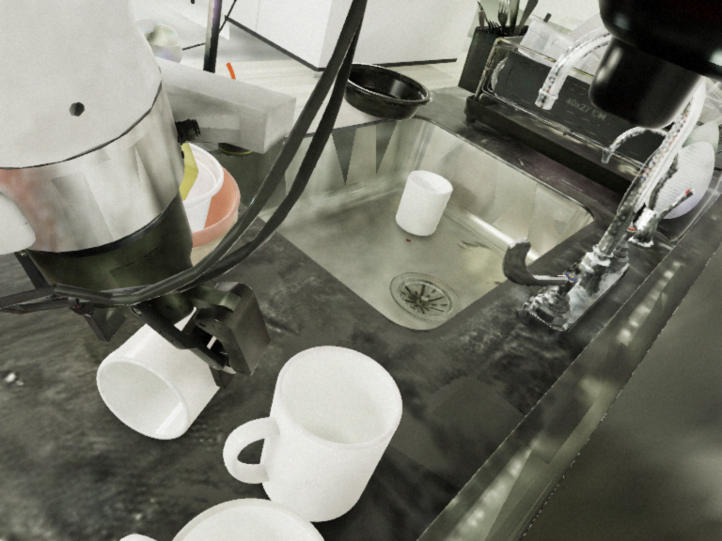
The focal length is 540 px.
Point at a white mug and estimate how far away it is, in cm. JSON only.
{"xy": [332, 451], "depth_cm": 30.2}
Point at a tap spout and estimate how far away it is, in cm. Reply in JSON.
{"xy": [629, 209], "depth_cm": 59.6}
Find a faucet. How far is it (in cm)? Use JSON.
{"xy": [650, 225], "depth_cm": 81.4}
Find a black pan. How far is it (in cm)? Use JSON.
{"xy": [380, 90], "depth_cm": 108.1}
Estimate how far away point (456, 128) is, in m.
1.039
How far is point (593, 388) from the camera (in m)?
0.377
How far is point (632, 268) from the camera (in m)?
0.765
